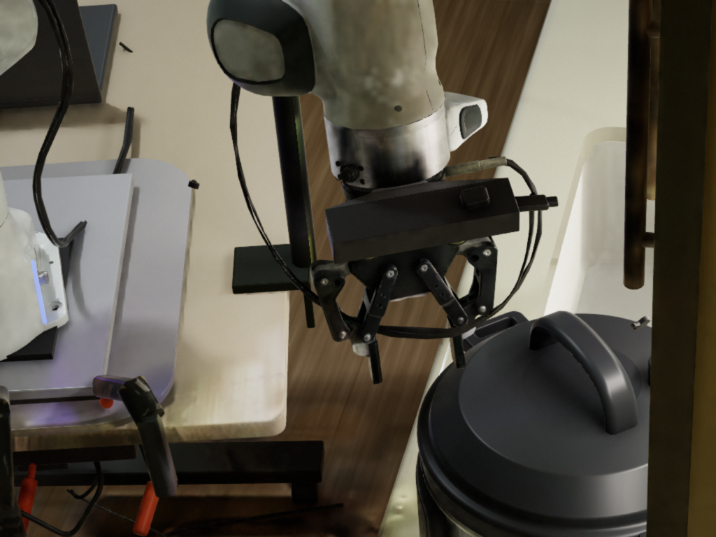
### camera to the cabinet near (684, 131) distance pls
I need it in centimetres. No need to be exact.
About 74 cm.

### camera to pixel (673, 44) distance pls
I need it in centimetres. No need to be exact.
About 72 cm.

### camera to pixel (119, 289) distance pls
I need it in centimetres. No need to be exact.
About 207 cm.

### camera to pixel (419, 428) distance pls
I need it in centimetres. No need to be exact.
About 163 cm.

